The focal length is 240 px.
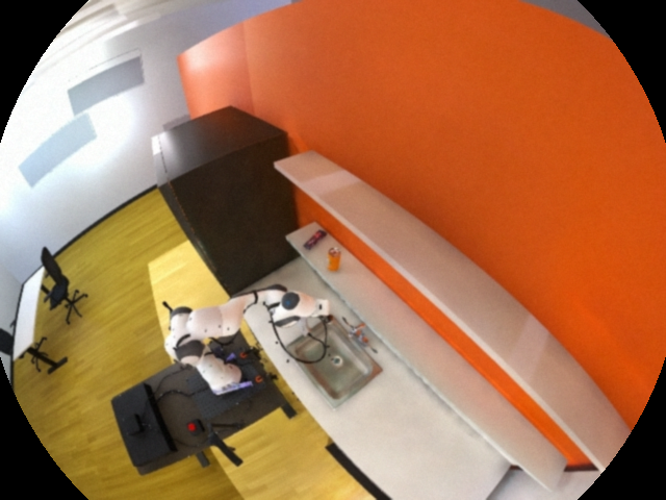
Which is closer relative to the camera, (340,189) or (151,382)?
(340,189)

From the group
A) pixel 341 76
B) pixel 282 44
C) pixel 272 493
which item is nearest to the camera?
pixel 341 76

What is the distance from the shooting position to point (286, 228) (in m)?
1.52

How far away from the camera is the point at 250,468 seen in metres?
1.39

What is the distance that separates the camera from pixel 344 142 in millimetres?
800

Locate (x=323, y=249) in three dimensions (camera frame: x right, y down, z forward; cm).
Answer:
(-4.9, -0.3, 118.8)

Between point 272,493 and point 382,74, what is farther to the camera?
point 272,493

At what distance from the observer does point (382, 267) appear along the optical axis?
40.01 inches

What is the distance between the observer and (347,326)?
1447mm

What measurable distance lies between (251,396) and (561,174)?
5.294 feet

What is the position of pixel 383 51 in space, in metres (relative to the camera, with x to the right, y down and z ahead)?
(0.132, -0.517, 0.470)

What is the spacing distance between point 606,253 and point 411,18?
66.8 centimetres

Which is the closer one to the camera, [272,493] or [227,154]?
[227,154]

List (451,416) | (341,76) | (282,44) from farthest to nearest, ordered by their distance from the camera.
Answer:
(451,416) > (282,44) > (341,76)

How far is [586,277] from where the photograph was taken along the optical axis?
12.59 inches

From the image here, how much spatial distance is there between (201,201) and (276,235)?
0.58 m

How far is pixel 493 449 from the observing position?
85.2 centimetres

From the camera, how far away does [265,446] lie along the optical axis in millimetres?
1549

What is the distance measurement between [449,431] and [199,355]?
1.34m

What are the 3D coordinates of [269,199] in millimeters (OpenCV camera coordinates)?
(-354, -279, 1281)

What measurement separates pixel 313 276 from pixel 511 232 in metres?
1.37

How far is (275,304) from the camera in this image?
2.947ft

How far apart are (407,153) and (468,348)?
2.426 ft
